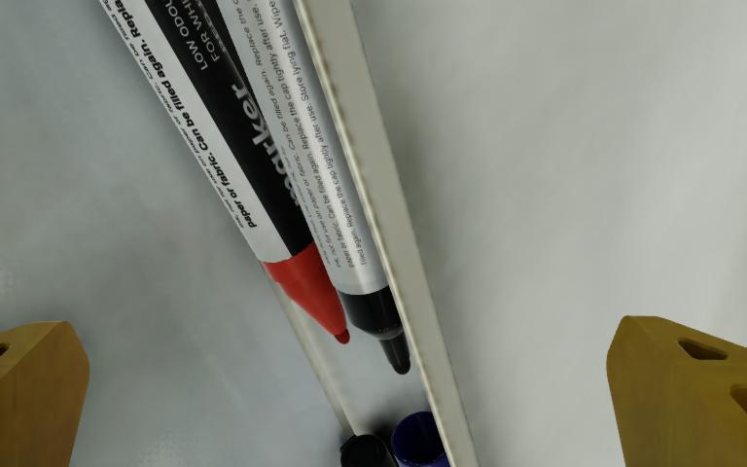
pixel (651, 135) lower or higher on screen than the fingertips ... higher
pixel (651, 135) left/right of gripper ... right
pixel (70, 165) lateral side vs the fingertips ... left
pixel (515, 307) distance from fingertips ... 0.22 m
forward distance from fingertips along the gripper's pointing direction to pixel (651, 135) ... 0.27 m
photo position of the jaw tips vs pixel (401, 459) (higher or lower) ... higher
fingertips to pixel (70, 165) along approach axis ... 0.03 m
